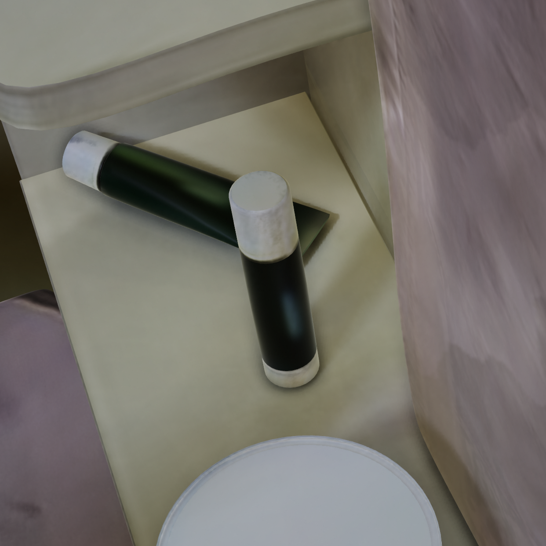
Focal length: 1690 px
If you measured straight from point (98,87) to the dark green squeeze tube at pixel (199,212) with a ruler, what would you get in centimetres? Approximately 13.3 centimetres.
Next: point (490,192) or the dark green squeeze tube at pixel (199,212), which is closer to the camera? Point (490,192) is in front.
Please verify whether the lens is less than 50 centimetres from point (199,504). Yes.
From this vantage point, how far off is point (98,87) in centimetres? Maybe 36.8 centimetres.
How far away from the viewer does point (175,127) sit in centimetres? 53.9 centimetres, roughly.
